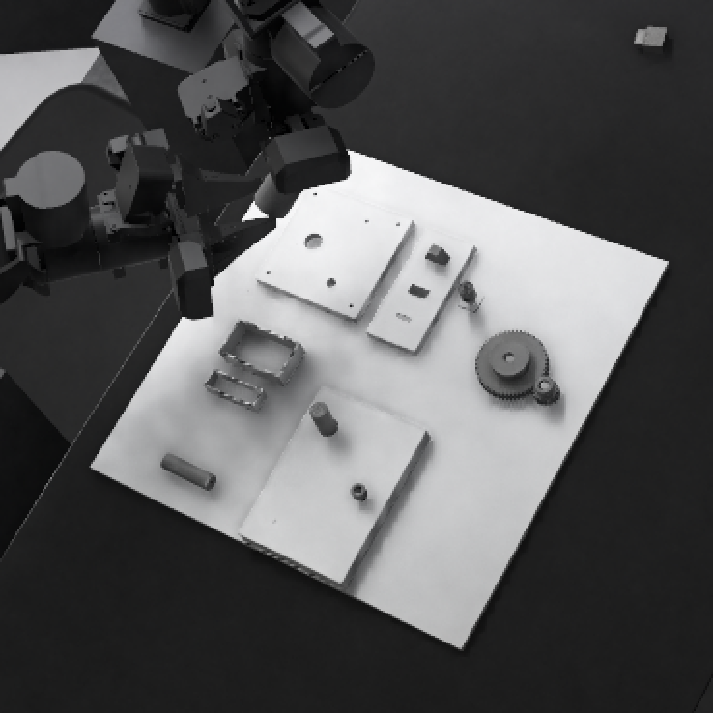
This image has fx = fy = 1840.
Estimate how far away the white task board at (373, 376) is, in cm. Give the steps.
True size ≈ 38.5 cm
Endpoints: (277, 560), (470, 193)
Size in the image = √((470 - 277)² + (560 - 193)²) = 415 px
Depth = focal length × true size / size in the image = 1840 × 38.5 / 415 = 170.7 cm
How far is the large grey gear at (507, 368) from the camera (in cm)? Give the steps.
True size ≈ 6.3 cm
Endpoints: (488, 392), (533, 336)
Size in the image = √((533 - 488)² + (392 - 336)²) = 72 px
Depth = focal length × true size / size in the image = 1840 × 6.3 / 72 = 161.0 cm
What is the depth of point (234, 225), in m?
1.572
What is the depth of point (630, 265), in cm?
159.5
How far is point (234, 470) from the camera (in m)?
1.618
